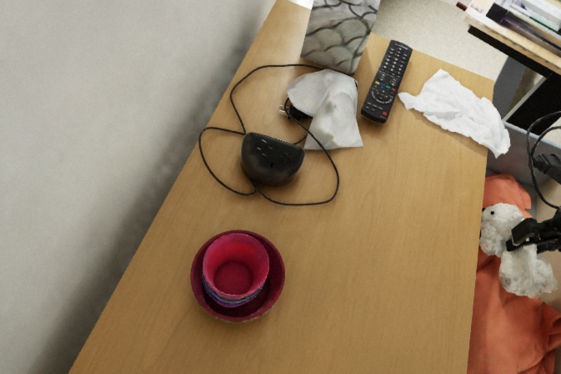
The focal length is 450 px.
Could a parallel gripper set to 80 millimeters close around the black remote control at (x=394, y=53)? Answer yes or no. yes
